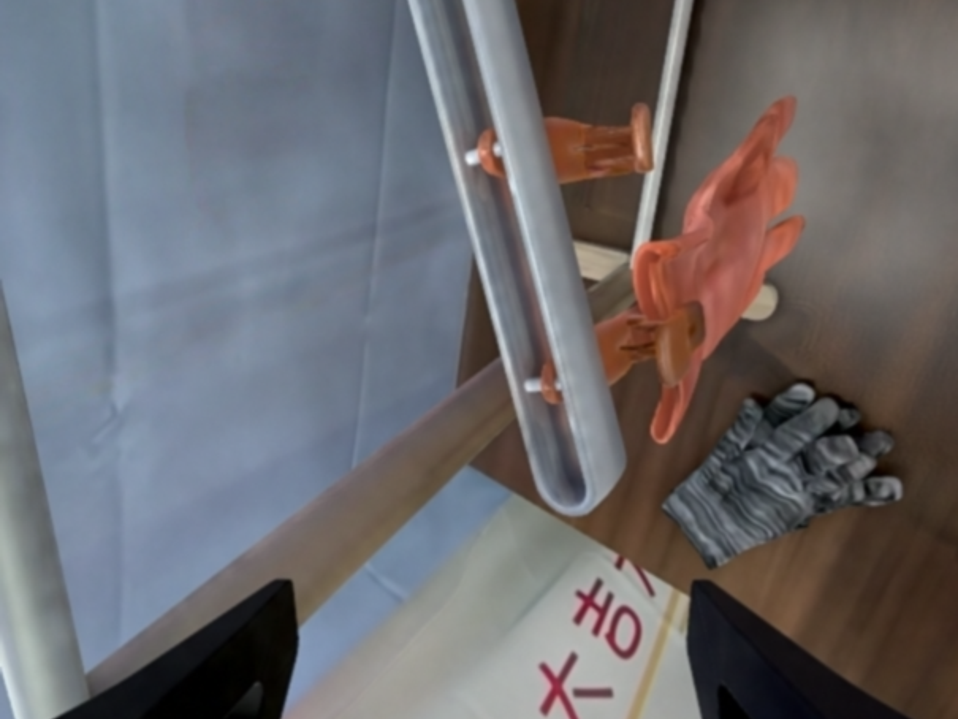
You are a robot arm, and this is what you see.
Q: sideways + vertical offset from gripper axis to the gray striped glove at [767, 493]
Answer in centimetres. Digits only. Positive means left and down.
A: (-20.3, 19.8)
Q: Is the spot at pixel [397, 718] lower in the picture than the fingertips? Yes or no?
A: yes
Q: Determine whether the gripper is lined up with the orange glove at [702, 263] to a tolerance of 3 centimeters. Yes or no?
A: no
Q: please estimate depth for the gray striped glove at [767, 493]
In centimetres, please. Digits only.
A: 47.4
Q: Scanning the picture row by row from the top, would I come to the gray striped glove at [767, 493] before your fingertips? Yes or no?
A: yes
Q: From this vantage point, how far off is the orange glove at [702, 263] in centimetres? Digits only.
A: 23.4
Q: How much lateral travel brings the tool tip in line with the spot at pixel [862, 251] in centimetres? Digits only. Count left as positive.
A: -25.0
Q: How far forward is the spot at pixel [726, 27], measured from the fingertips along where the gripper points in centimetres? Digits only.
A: 38.9
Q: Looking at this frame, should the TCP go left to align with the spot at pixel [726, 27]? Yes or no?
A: no
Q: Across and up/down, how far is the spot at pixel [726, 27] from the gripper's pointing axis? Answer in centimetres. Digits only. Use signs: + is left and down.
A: (-16.0, -14.4)
